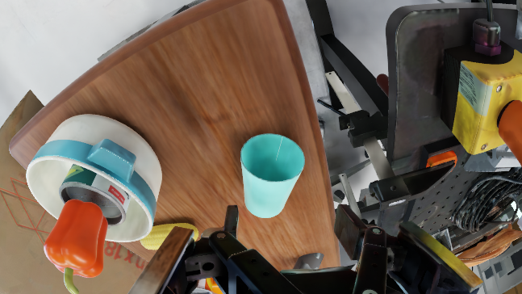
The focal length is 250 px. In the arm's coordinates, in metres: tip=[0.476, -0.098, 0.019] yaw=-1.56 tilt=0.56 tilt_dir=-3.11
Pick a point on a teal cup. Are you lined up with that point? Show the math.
Teal cup: at (262, 157)
Spot straight below the gripper: (284, 190)
Error right in the image ≈ -0.014 m
Error up in the image ≈ -0.008 m (as if seen from straight overhead; perspective puts the point's pixel above the landing spot)
Image right, in the arm's axes = (cos(yaw), sin(yaw)) = (cos(-1.56), sin(-1.56)) = (0.011, -1.000)
Image up, in the arm's axes = (-sin(yaw), cos(yaw)) = (1.000, 0.011)
Move = error right * image right + error up * image up = -0.014 * (0.011, -1.000) + (-0.008) * (1.000, 0.011) = (-0.008, 0.014) m
Goal = tip + move = (0.476, -0.098) + (-0.008, 0.014) = (0.468, -0.084) m
Distance to move = sqrt((-0.008)^2 + 0.014^2) = 0.016 m
Lined up (within 0.02 m)? 0.016 < 0.02, so yes
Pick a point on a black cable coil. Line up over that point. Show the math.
Black cable coil: at (507, 194)
Spot straight below the gripper: (284, 190)
Error right in the image ≈ 0.337 m
Error up in the image ≈ -0.025 m
Image right, in the arm's axes = (cos(yaw), sin(yaw)) = (cos(-1.56), sin(-1.56)) = (0.011, -1.000)
Image up, in the arm's axes = (-sin(yaw), cos(yaw)) = (1.000, 0.011)
Move = error right * image right + error up * image up = 0.337 * (0.011, -1.000) + (-0.025) * (1.000, 0.011) = (-0.021, -0.337) m
Goal = tip + move = (0.476, -0.098) + (-0.021, -0.337) = (0.455, -0.435) m
Distance to move = sqrt((-0.021)^2 + (-0.337)^2) = 0.338 m
Lined up already (within 0.02 m)? 0.338 >= 0.02, so no
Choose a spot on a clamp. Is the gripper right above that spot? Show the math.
Clamp: at (362, 128)
Spot straight below the gripper: (284, 190)
Error right in the image ≈ 0.111 m
Error up in the image ≈ -0.018 m (as if seen from straight overhead; perspective puts the point's pixel above the landing spot)
Image right, in the arm's axes = (cos(yaw), sin(yaw)) = (cos(-1.56), sin(-1.56)) = (0.011, -1.000)
Image up, in the arm's axes = (-sin(yaw), cos(yaw)) = (1.000, 0.011)
Move = error right * image right + error up * image up = 0.111 * (0.011, -1.000) + (-0.018) * (1.000, 0.011) = (-0.017, -0.111) m
Goal = tip + move = (0.476, -0.098) + (-0.017, -0.111) = (0.459, -0.209) m
Distance to move = sqrt((-0.017)^2 + (-0.111)^2) = 0.112 m
Lined up (within 0.02 m)? 0.112 >= 0.02, so no
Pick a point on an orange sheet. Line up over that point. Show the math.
Orange sheet: at (502, 240)
Spot straight below the gripper: (284, 190)
Error right in the image ≈ 0.382 m
Error up in the image ≈ -0.095 m
Image right, in the arm's axes = (cos(yaw), sin(yaw)) = (cos(-1.56), sin(-1.56)) = (0.011, -1.000)
Image up, in the arm's axes = (-sin(yaw), cos(yaw)) = (1.000, 0.011)
Move = error right * image right + error up * image up = 0.382 * (0.011, -1.000) + (-0.095) * (1.000, 0.011) = (-0.091, -0.383) m
Goal = tip + move = (0.476, -0.098) + (-0.091, -0.383) = (0.385, -0.481) m
Distance to move = sqrt((-0.091)^2 + (-0.383)^2) = 0.394 m
Lined up already (within 0.02 m)? 0.394 >= 0.02, so no
